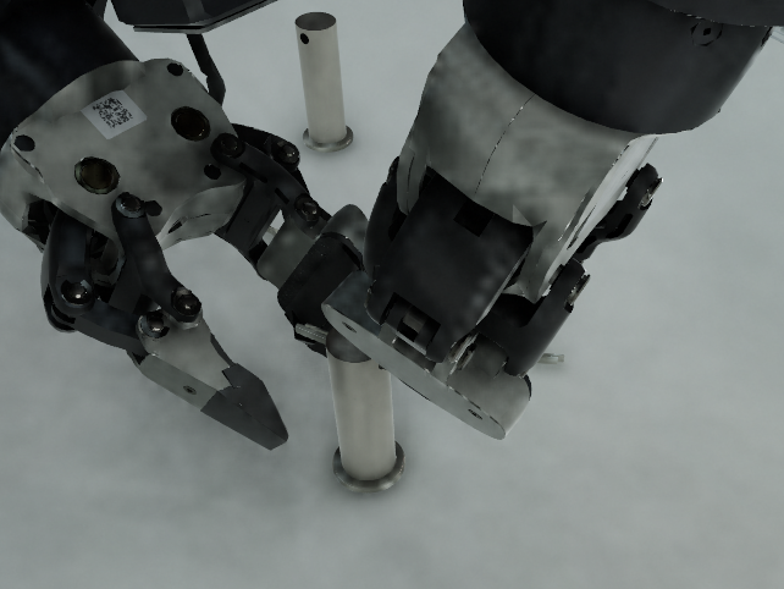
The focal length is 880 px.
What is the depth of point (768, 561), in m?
0.30
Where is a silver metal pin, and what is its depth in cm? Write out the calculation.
Location: (377, 449)
Edge pixels: (334, 411), (393, 408)
Size in the image = √((393 - 334)² + (411 - 408)²) = 59 px
Physical size ≈ 2.0 cm
Depth = focal length · physical size / size in the image = 880 · 2.0 / 59 = 29.8 cm
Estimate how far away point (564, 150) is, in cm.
15.4
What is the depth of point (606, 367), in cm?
36.3
